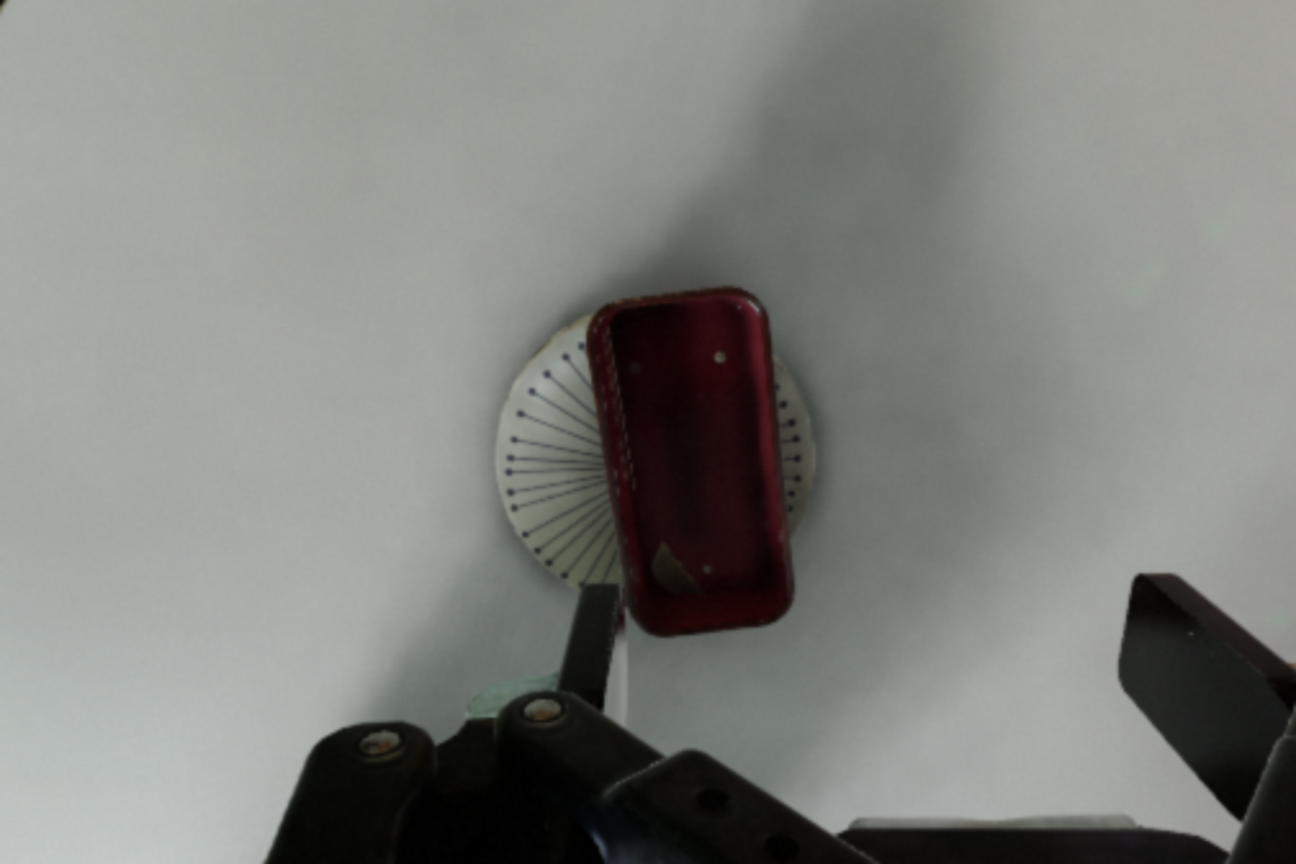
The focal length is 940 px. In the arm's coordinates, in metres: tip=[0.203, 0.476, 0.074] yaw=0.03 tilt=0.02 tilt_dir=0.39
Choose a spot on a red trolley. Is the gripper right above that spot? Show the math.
Red trolley: pixel (705, 495)
Spot straight below the gripper: (771, 413)
Gap right in the picture ≈ -0.023 m
Gap up in the picture ≈ -0.017 m
Picture right, in the arm's axes = (cos(yaw), sin(yaw)) = (cos(0.03), sin(0.03)) = (1.000, 0.030)
Picture up, in the arm's axes = (-sin(yaw), cos(yaw)) = (-0.030, 1.000)
Move = gap right * picture right + gap up * picture up = -0.023 * (1.000, 0.030) + (-0.017) * (-0.030, 1.000) = (-0.022, -0.018) m
New position = tip + move = (0.203, 0.476) + (-0.022, -0.018) = (0.181, 0.458) m
Distance to move = sqrt((-0.022)^2 + (-0.018)^2) = 0.028 m
Lined up (within 0.02 m)? 0.028 >= 0.02, so no
